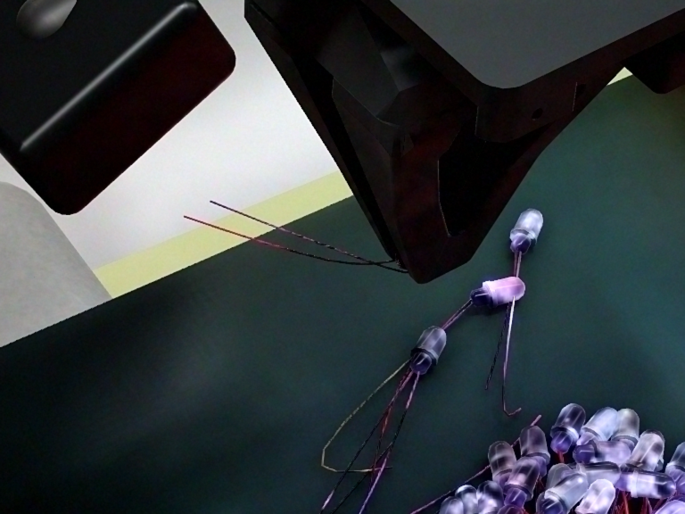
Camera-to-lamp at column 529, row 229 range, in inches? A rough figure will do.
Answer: 27
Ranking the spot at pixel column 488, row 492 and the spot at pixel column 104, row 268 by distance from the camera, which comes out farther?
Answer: spot at pixel column 104, row 268
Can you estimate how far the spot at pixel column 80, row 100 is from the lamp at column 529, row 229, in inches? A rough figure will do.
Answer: 10
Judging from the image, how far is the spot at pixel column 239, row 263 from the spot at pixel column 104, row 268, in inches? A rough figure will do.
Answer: 37
